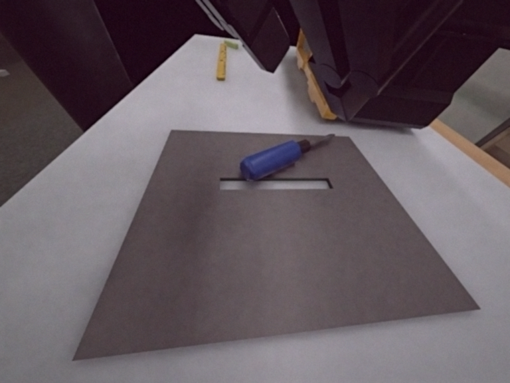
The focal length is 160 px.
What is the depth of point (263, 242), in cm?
11.4
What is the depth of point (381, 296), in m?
0.100
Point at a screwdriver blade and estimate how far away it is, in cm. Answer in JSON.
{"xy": [305, 145], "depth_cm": 16.4}
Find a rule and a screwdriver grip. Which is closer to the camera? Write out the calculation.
Rule: at (221, 57), depth: about 36.9 cm
Screwdriver grip: at (264, 166), depth: about 13.7 cm
Comparison: 13.7 < 36.9
Answer: screwdriver grip
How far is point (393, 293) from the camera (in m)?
0.101
